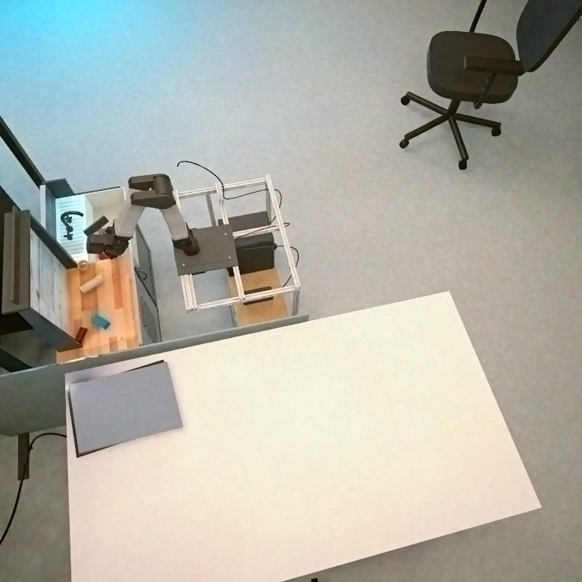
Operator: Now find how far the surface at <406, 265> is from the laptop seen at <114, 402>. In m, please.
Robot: ~1.63 m
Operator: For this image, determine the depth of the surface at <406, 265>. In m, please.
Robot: ~2.46 m
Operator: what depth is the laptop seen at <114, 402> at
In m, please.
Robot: ~1.41 m
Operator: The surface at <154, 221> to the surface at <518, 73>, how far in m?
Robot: ~1.94 m
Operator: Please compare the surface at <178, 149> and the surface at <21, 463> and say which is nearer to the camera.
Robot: the surface at <21, 463>
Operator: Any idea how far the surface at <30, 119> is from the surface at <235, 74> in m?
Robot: ~1.30 m
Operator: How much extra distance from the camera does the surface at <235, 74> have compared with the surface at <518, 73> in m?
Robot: ~0.93 m
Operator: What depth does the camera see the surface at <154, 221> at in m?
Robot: ~2.54 m
